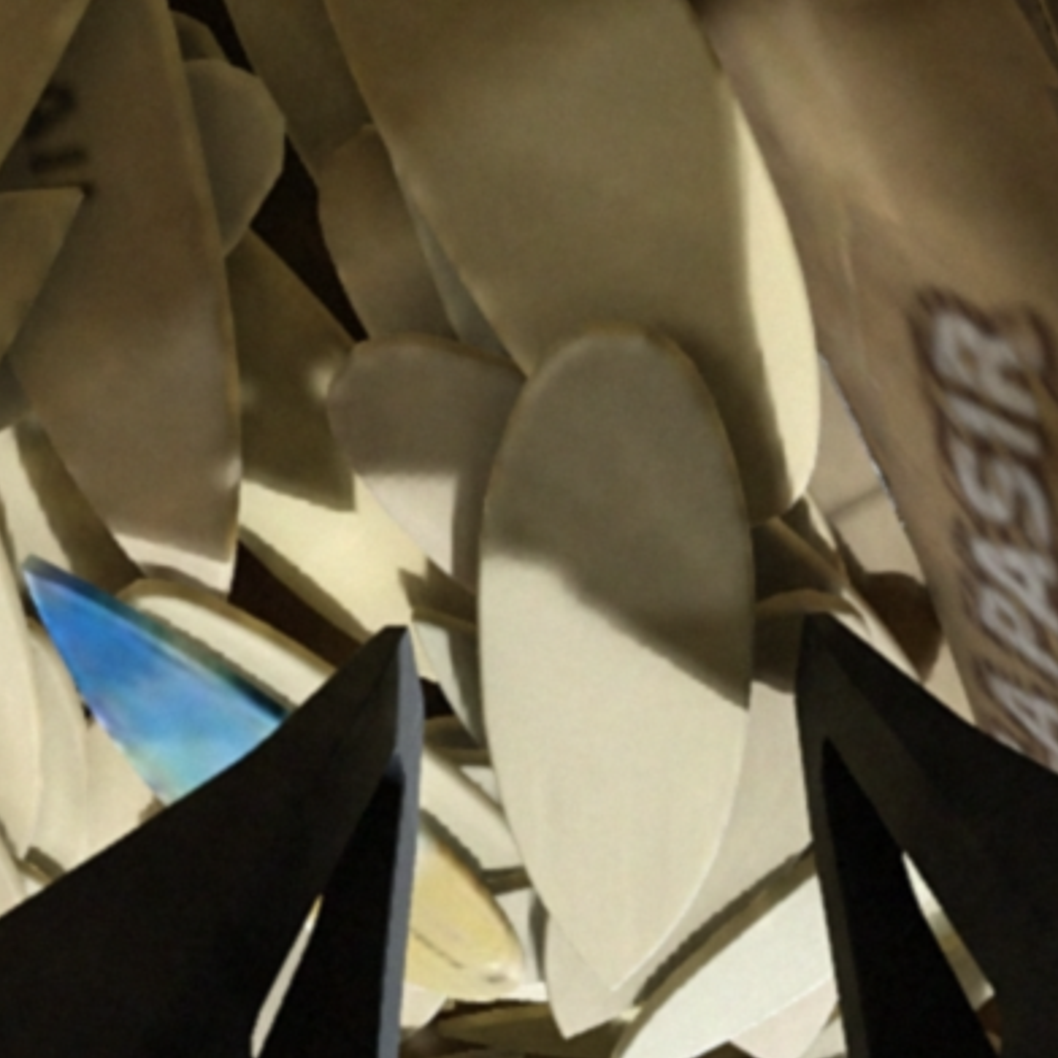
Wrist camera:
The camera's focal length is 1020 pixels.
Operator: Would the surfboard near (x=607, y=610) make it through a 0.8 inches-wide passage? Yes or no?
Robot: no
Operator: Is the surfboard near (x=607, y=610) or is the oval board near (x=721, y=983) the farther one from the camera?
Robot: oval board
